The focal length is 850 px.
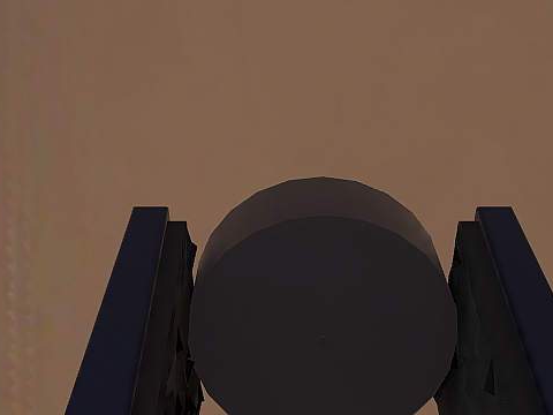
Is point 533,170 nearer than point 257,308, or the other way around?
point 257,308

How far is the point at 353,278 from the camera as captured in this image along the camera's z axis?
0.274 feet

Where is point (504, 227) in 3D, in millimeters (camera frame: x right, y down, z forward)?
(23, 2, 85)

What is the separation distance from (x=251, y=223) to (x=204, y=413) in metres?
0.124

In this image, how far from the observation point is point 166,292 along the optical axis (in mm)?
78

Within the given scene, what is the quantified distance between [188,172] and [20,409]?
7.4 centimetres

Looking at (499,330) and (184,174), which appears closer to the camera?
(499,330)

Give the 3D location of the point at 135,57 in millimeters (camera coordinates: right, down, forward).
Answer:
(-30, -32, 177)

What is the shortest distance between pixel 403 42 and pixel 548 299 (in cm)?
10.3

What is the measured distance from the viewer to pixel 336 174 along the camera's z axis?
0.179 metres

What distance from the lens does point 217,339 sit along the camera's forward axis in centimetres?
8.7

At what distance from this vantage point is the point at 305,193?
3.42 inches

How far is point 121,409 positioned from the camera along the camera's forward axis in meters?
0.066

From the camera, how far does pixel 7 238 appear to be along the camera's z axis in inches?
7.55

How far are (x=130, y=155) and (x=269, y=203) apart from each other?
0.333 feet

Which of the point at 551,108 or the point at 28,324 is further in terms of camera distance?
the point at 28,324

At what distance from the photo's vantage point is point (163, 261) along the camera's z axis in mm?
82

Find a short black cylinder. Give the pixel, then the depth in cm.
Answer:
[319, 281], 8.4 cm
